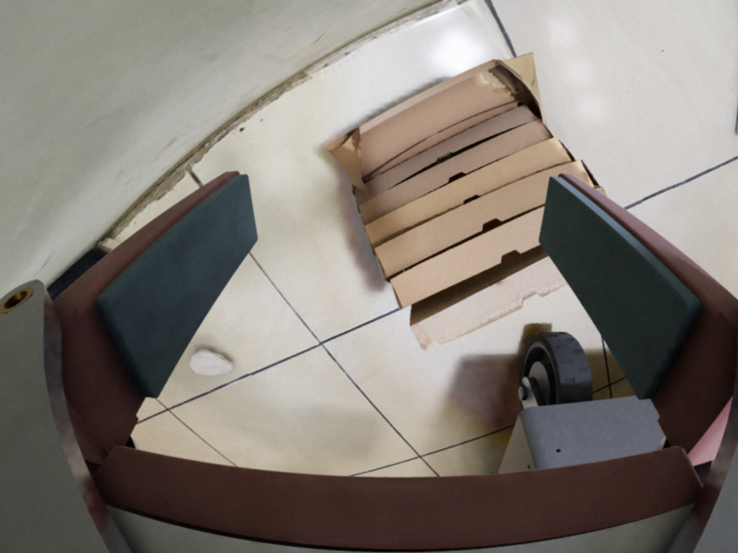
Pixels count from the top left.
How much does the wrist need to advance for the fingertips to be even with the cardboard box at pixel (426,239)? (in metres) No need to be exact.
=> Roughly 0.15 m.
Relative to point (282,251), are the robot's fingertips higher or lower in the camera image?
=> Higher.
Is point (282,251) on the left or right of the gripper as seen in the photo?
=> Left.
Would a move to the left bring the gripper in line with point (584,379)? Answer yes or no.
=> No.
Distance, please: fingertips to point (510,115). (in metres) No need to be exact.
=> Roughly 0.25 m.
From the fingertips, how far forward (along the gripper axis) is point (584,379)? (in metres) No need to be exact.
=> Roughly 0.18 m.
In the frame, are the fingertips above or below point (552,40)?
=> Below.
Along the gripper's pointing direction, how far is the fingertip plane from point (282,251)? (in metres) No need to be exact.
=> Roughly 0.32 m.
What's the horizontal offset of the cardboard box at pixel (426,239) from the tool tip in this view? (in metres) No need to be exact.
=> Right by 0.02 m.
